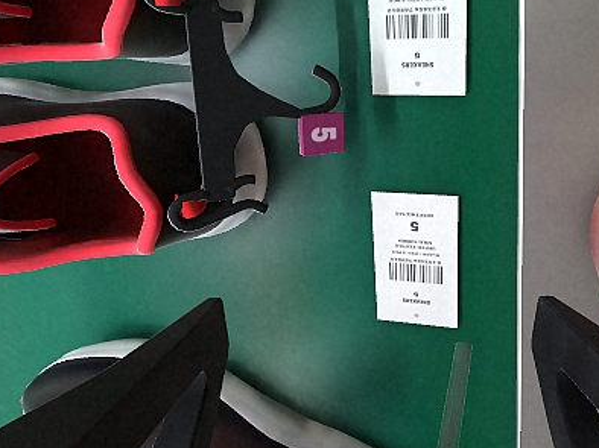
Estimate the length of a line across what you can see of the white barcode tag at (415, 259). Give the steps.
Real span ≈ 4.6 cm
Opposite edges: (373, 259), (457, 259)
Span in pixels = 457 - 373 = 84 px
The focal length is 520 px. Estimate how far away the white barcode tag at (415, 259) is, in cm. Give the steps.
Distance from the camera = focal length · real span / span in pixels = 520 · 4.6 / 84 = 28.5 cm
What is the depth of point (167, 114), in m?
0.251
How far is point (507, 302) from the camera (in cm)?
28.4
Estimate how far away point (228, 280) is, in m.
0.326
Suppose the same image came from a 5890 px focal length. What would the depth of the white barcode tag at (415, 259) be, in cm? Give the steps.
Distance from the camera = focal length · real span / span in pixels = 5890 · 4.6 / 84 = 322.5 cm
